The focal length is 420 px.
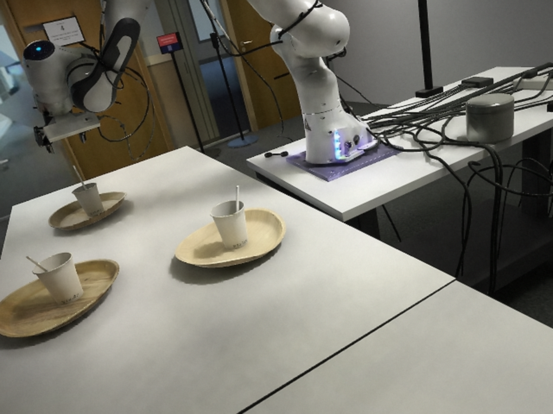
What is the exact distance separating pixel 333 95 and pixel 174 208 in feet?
1.838

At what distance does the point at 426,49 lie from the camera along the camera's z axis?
62.09 inches

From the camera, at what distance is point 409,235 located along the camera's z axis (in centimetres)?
220.5

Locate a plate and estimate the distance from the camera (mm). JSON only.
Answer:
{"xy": [110, 202], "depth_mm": 1433}

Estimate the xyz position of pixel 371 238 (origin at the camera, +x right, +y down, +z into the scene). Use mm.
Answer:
(190, 63, 847)

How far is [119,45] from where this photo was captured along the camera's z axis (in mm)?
959

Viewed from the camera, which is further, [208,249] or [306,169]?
[306,169]

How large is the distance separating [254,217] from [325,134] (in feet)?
1.044

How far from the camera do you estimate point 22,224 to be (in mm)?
1435

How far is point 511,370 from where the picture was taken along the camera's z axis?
502 millimetres

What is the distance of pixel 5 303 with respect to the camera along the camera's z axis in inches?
35.00

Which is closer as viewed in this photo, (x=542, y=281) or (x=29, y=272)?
(x=29, y=272)

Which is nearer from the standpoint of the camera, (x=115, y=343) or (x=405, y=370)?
(x=405, y=370)

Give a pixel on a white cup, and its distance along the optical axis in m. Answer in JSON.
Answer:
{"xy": [58, 287], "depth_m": 0.852}

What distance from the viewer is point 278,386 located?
561 millimetres

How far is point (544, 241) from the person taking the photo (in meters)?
1.551

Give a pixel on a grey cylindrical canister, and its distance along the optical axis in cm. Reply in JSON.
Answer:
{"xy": [492, 126], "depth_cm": 106.3}

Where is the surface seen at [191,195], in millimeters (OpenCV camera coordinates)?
(-266, -36, 1320)

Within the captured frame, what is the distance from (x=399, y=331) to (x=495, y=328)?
12.4 centimetres

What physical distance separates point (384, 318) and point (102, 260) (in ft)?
2.207
